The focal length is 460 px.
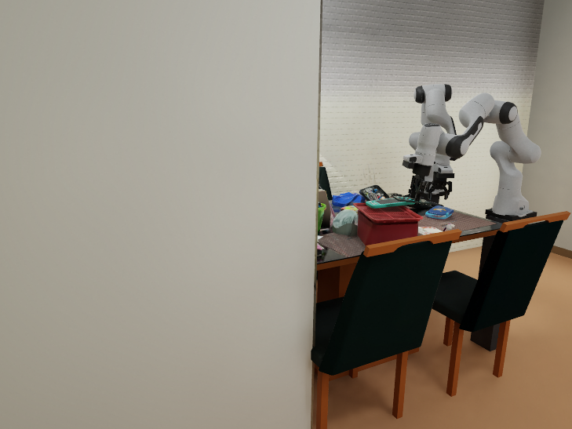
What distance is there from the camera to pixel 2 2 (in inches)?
43.17

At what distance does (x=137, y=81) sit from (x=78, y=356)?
83.5cm

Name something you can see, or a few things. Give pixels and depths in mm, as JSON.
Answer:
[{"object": "blue case", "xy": [437, 212], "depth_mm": 2421}, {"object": "grey plastic bag", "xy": [343, 223], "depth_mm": 2195}, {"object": "turquoise game console", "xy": [384, 201], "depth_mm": 2157}]

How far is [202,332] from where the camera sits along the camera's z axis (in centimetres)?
155.4

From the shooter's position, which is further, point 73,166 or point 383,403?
point 383,403

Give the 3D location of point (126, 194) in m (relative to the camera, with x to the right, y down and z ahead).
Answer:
(-0.464, -0.059, 1.332)

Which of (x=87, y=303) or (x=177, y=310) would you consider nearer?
(x=87, y=303)

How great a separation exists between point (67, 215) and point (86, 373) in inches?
19.87

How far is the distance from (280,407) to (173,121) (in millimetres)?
1171

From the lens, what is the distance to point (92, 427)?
145.0 centimetres

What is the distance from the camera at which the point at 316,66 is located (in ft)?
4.996

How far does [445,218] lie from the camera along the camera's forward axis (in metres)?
2.401

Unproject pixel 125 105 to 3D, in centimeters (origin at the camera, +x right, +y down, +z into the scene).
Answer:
(-44.6, -30.4, 127.6)

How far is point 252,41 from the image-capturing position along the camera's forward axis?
1.402 metres

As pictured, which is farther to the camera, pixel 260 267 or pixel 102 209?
pixel 260 267

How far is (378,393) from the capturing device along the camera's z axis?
88.56 inches

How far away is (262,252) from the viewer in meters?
1.592

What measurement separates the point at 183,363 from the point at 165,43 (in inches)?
40.21
